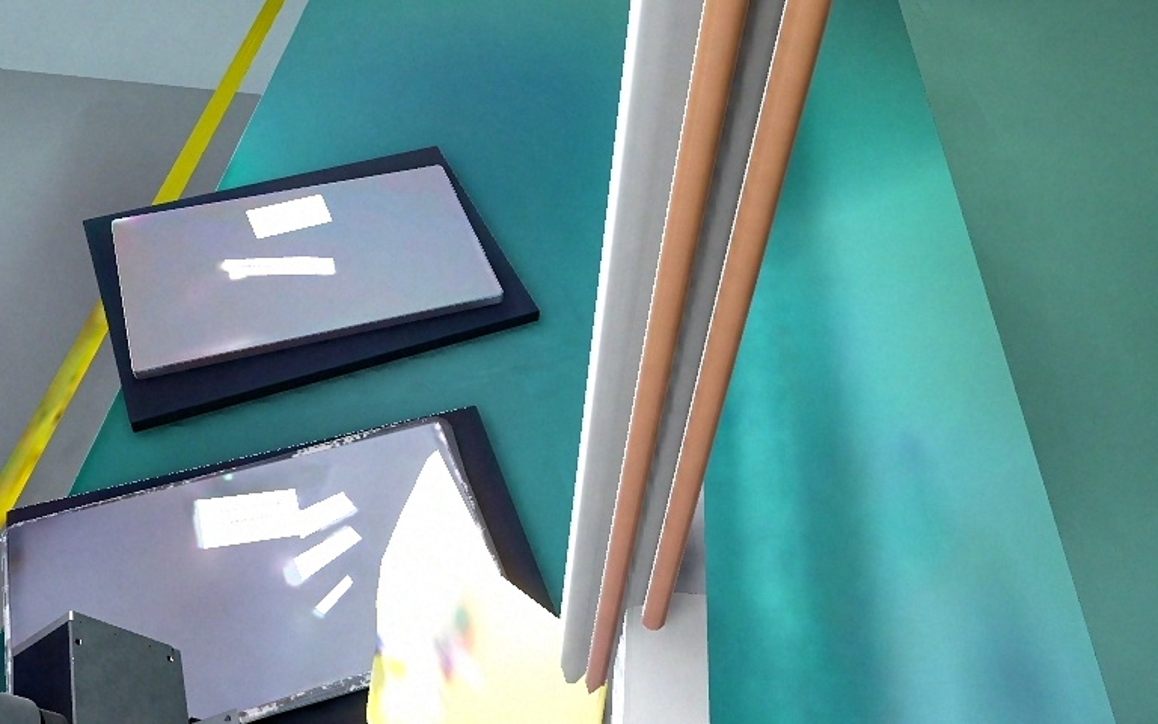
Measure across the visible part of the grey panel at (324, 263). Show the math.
Actual span ≈ 36.8 cm
Edges: (122, 300), (476, 237)
Span in pixels = sqrt((476 - 122)^2 + (300 - 237)^2) = 360 px
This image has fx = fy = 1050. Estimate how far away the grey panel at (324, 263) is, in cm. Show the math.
Depth = focal length * actual span / span in pixels = 1050 * 36.8 / 360 = 107.3 cm
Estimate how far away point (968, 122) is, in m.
1.439
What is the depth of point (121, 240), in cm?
110.6
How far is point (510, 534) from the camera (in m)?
0.906
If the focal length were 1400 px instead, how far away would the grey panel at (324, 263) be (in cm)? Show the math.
Depth = focal length * actual span / span in pixels = 1400 * 36.8 / 360 = 143.1 cm
